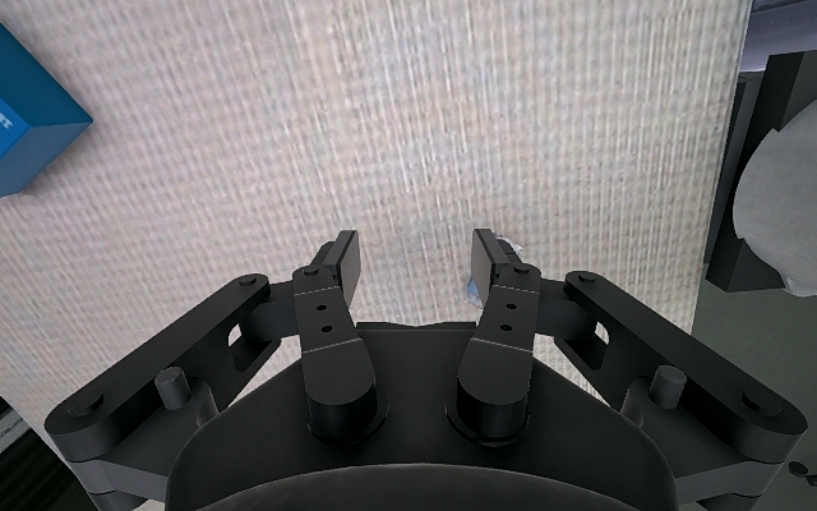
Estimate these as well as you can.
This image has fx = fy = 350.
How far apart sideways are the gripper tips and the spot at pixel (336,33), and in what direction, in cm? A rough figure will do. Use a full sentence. The lateral move that lines the hand up with the spot at pixel (336,33) is 5 cm to the left.
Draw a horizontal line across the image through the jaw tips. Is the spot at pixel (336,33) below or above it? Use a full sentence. In the image, the spot at pixel (336,33) is above the jaw tips.
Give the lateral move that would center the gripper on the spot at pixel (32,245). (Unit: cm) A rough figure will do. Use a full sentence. To be in line with the spot at pixel (32,245), the fingertips should slide 33 cm to the left.
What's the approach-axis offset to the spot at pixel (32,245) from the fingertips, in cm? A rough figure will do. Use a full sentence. The forward offset of the spot at pixel (32,245) from the gripper's fingertips along the gripper's pointing direction is 13 cm.
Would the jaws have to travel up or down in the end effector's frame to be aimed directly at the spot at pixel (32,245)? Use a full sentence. In the gripper's own frame, the vertical direction toward the spot at pixel (32,245) is down.
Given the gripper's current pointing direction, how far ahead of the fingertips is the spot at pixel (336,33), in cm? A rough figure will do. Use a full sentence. The forward offset of the spot at pixel (336,33) from the gripper's fingertips along the gripper's pointing direction is 13 cm.
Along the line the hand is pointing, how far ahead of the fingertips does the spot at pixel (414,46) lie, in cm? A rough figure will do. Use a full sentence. In the pointing direction, the distance still to close between the jaws and the spot at pixel (414,46) is 13 cm.
